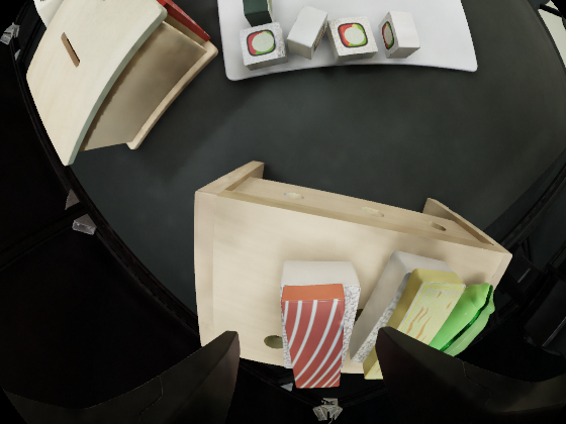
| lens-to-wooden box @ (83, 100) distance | 0.114 metres. |
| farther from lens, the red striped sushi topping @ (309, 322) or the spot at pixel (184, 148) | The spot at pixel (184, 148). |
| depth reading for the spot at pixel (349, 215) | 0.116 metres. |
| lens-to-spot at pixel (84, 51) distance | 0.101 metres. |
